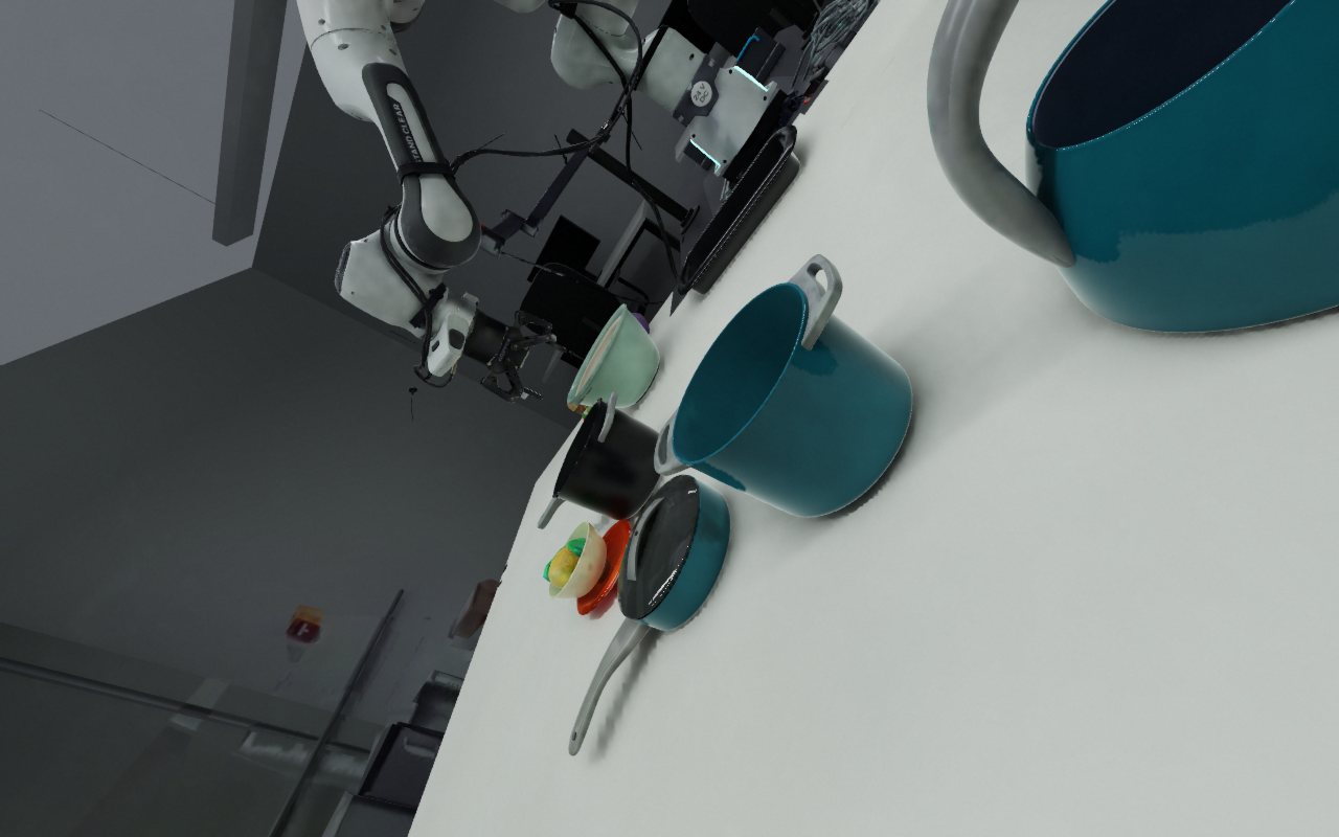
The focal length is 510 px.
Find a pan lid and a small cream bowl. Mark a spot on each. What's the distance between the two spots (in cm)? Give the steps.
Pan lid: pixel (660, 548), depth ~ 35.0 cm
Small cream bowl: pixel (592, 562), depth ~ 49.1 cm
Difference in the image plane ~ 8.4 cm
Depth difference = 49.1 - 35.0 = 14.1 cm
Total distance = sqrt(difference in the image plane**2 + depth difference**2) = sqrt(8.4**2 + 14.1**2) = 16.4 cm
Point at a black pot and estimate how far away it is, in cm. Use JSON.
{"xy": [610, 451], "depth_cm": 50.1}
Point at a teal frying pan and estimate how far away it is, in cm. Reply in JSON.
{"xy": [709, 519], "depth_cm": 34.7}
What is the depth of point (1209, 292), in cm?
15.0
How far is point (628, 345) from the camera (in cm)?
69.3
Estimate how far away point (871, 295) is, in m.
0.346
